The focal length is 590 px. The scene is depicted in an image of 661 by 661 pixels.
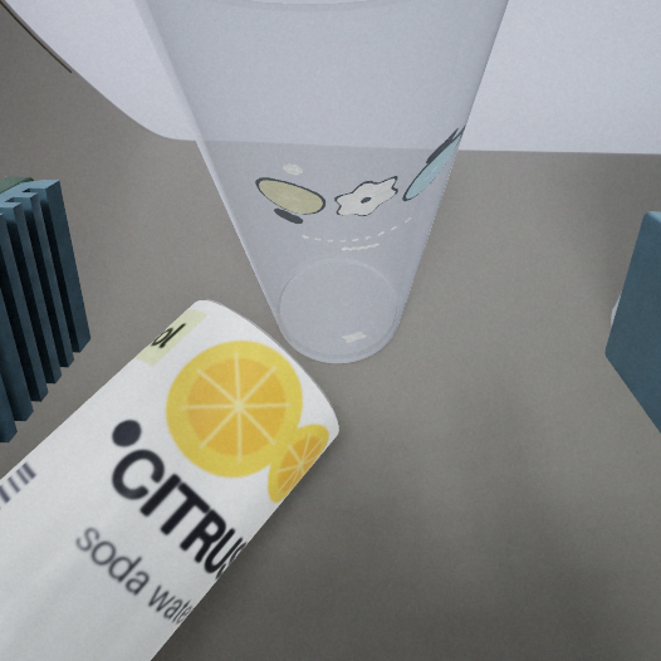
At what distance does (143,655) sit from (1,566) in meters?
0.040

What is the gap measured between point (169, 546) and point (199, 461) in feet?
0.066

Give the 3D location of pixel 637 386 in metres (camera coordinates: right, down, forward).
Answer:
(0.041, 0.007, 0.077)

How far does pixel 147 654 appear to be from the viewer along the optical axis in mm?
145

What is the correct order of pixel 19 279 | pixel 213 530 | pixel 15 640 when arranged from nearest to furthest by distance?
pixel 19 279
pixel 15 640
pixel 213 530

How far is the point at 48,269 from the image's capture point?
0.077 metres

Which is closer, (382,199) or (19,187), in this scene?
(19,187)

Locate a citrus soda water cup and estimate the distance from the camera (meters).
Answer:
(176, 451), 0.144 meters

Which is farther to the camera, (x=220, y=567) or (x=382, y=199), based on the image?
(x=220, y=567)

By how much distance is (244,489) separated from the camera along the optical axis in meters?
0.151

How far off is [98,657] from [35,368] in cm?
9.0

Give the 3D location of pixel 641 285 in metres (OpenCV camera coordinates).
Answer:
(0.042, -0.006, 0.077)

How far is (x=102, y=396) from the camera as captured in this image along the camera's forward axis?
15.6 cm

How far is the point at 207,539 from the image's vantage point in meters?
0.146

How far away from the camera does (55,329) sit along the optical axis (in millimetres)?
80

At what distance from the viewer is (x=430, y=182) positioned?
0.455 feet

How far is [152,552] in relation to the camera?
0.138 meters

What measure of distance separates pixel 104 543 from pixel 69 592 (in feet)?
0.038
